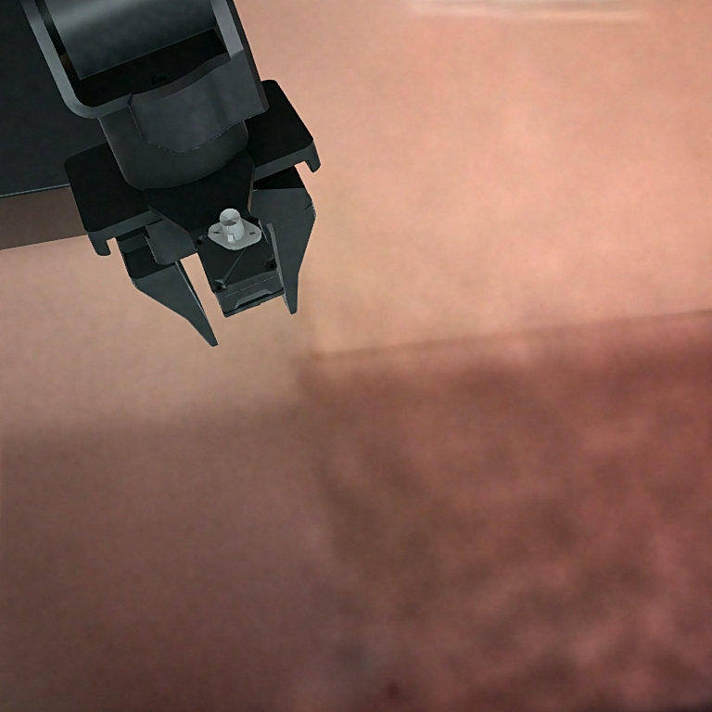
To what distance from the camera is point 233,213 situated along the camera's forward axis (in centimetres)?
45.4

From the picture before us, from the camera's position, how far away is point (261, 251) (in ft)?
1.51

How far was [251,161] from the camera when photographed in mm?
516

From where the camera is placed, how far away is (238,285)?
0.46 metres

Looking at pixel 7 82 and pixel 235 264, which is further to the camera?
pixel 7 82

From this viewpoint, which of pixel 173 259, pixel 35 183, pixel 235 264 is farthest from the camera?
pixel 35 183

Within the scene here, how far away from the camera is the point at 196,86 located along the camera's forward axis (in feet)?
1.59

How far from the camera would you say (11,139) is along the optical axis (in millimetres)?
1230

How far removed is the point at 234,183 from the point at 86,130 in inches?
30.62

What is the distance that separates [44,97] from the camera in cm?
123.9

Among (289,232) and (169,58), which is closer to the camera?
(169,58)

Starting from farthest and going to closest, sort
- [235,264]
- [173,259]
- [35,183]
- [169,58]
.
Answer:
[35,183] > [173,259] > [169,58] > [235,264]

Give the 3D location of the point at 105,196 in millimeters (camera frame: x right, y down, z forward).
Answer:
(-106, -68, 529)

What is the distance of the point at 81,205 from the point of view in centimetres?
52.8

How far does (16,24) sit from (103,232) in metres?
0.82

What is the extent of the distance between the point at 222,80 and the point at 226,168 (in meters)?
0.04

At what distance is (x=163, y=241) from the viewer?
1.715ft

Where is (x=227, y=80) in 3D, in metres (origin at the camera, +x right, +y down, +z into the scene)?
(-0.051, -0.109, 0.494)

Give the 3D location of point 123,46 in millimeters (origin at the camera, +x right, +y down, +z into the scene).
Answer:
(-88, -117, 475)

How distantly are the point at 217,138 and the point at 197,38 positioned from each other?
40mm

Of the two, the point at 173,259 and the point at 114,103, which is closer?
the point at 114,103

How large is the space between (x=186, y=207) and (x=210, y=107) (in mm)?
41

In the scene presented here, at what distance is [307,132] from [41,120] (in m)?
0.78
